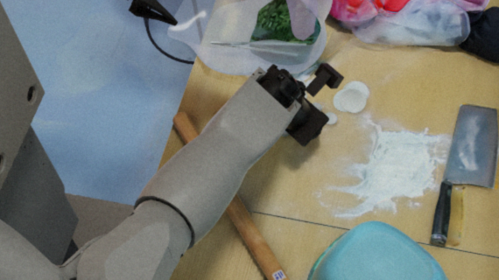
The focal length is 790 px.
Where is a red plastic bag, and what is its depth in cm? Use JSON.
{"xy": [361, 6], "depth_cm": 156.2}
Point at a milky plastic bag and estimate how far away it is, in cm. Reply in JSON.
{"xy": [423, 12], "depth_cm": 155.0}
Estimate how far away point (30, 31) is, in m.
2.572
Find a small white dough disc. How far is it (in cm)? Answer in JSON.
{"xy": [352, 100], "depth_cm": 150.6}
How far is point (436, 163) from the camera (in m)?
1.432
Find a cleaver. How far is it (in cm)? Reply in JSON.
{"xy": [469, 156], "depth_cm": 143.2}
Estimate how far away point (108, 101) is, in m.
2.411
